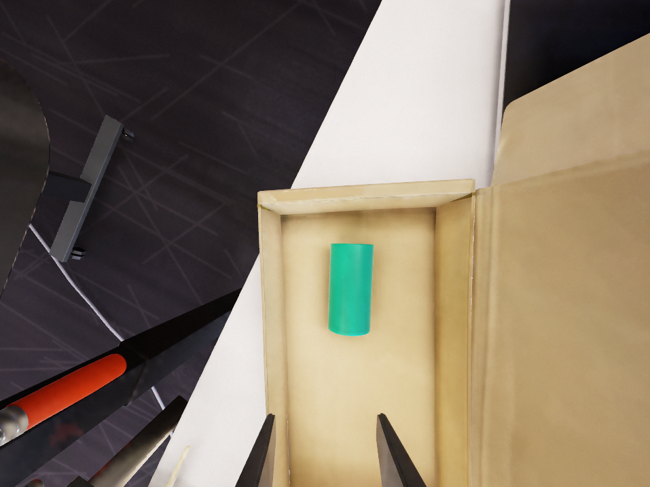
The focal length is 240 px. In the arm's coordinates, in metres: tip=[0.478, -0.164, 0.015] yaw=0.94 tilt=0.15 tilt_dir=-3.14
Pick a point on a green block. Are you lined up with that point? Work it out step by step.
Green block: at (358, 259)
Where the gripper would land: (330, 337)
Error right in the picture ≈ 0.017 m
Error up in the picture ≈ 0.061 m
Picture right, in the arm's axes = (cos(yaw), sin(yaw)) = (cos(0.94), sin(0.94)) = (0.590, 0.808)
Picture up, in the arm's axes = (-sin(yaw), cos(yaw)) = (-0.808, 0.590)
Move = error right · picture right + error up · picture up = 0.017 · (0.590, 0.808) + 0.061 · (-0.808, 0.590) = (-0.039, 0.050) m
New position = tip + move = (0.478, -0.164) + (-0.039, 0.050) = (0.439, -0.114) m
Length of the move = √((-0.039)² + 0.050²) = 0.063 m
Lined up (within 0.02 m)? 0.063 ≥ 0.02, so no
